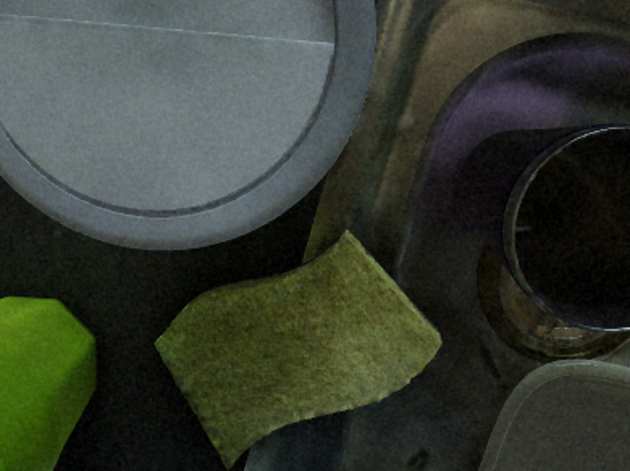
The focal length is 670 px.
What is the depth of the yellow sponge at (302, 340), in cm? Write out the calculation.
Actual size ≈ 10.9 cm
Edge pixels: (184, 395), (404, 293)
Size in the image = √((404 − 184)² + (395 − 293)²) = 242 px
Distance from the camera = focal length × actual size / size in the image = 670 × 10.9 / 242 = 30.2 cm
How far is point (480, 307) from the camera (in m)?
0.439
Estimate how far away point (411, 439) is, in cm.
45.0
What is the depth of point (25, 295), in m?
0.317
